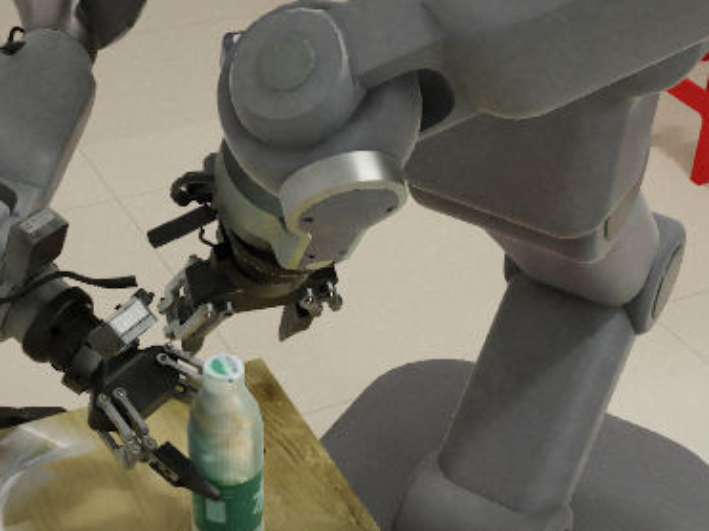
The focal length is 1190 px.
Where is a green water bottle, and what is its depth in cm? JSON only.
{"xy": [236, 430], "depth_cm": 88.5}
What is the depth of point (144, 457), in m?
0.92
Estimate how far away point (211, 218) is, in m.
0.64
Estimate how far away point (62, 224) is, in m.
0.92
